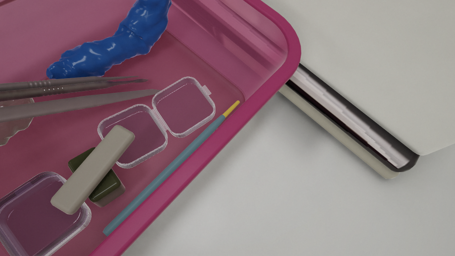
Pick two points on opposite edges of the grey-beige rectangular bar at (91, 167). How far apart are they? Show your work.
Actual size ≈ 1.3 cm
Endpoints: (83, 161), (103, 177)
Size in the image = √((103 - 83)² + (177 - 161)²) = 26 px
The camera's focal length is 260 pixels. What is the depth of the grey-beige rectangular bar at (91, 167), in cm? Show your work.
Depth = focal length × actual size / size in the image = 260 × 1.3 / 26 = 13.0 cm
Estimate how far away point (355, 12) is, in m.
0.139
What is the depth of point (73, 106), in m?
0.142
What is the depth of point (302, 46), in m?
0.175
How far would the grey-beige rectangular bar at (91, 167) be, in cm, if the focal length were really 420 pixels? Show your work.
Depth = focal length × actual size / size in the image = 420 × 1.3 / 26 = 21.0 cm
